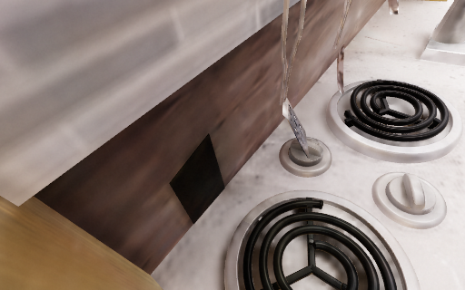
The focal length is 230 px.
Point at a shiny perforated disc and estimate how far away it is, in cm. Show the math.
Position in the image: (340, 60)
Edges: (340, 49), (340, 91)
Apparent size = 91 - 49 = 42 px
Actual size ≈ 3.8 cm
Depth = focal length · actual size / apparent size = 230 · 3.8 / 42 = 20.8 cm
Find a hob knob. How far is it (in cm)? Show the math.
Position in the image: (410, 197)
Edges: (399, 209), (422, 181)
Apparent size = √((422 - 399)² + (209 - 181)²) = 36 px
Actual size ≈ 3.0 cm
Depth = focal length · actual size / apparent size = 230 · 3.0 / 36 = 19.2 cm
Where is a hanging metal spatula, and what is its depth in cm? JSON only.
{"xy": [296, 123], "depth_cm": 17.9}
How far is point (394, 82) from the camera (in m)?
0.289
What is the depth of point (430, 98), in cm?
26.5
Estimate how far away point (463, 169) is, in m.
0.217
